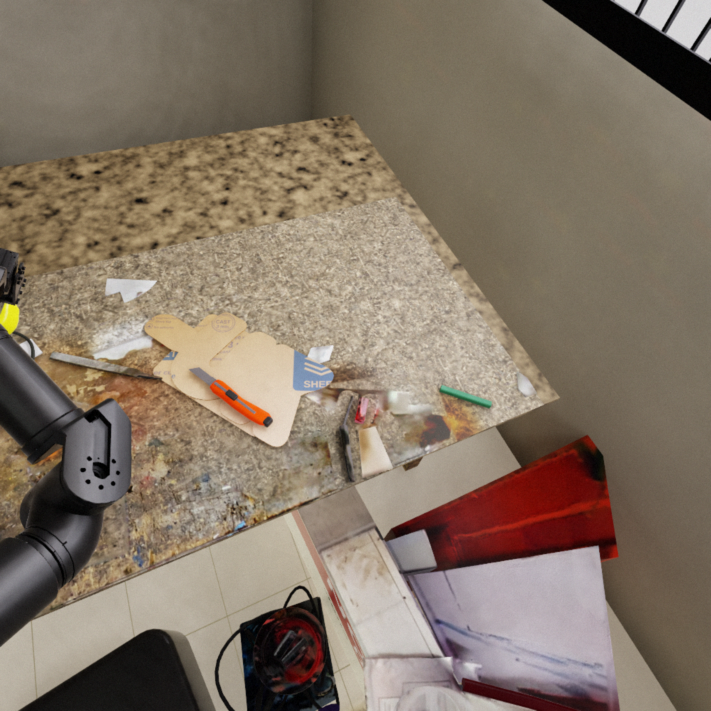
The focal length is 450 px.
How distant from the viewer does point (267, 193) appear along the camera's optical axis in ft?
4.409

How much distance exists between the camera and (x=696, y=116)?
0.983 metres

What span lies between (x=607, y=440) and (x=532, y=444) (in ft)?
1.322

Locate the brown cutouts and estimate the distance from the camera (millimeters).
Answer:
(277, 370), 1009 millimeters

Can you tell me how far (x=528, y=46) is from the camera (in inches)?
51.99

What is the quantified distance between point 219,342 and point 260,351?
9.8 centimetres

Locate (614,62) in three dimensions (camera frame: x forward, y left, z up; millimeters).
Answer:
(1107, -635, 718)

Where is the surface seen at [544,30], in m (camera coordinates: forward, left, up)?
(1.259, -0.525, 0.905)

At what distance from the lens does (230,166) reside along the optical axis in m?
1.395

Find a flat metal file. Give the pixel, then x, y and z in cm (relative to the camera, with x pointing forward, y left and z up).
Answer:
(69, 360), at (97.4, 61.6, -1.0)

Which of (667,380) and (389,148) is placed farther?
(389,148)

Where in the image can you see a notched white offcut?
[134,289]

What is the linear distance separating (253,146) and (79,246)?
62.2cm

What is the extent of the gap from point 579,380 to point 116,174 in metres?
1.593

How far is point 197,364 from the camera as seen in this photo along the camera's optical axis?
3.273 feet

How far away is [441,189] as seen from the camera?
1.937 m

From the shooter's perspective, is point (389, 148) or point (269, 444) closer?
point (269, 444)

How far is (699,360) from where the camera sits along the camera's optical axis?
1135 mm

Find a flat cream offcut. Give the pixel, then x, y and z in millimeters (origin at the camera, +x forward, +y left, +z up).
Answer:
(369, 440), at (944, -30, -178)

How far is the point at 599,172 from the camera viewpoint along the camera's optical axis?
1.233 meters

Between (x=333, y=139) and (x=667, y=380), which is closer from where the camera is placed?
(x=667, y=380)
